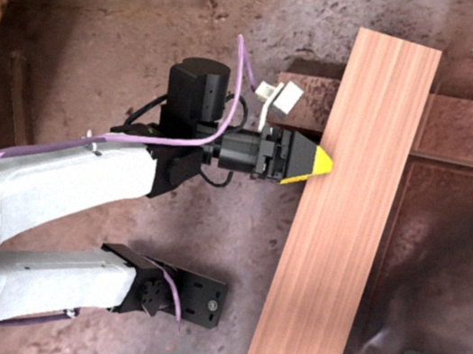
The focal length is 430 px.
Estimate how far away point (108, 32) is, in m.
0.808
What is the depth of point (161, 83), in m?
0.757
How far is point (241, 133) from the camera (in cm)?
54.5
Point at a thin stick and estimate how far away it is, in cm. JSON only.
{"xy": [24, 111], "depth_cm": 81.2}
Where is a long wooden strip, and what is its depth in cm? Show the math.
Pixel: (295, 313)
Endpoints: (286, 240), (370, 269)
Size in pixels = √((370 − 286)² + (269 − 240)²) = 89 px
Actual size ≈ 11.4 cm
Distance = focal length × actual size / size in pixels = 430 × 11.4 / 89 = 55.1 cm
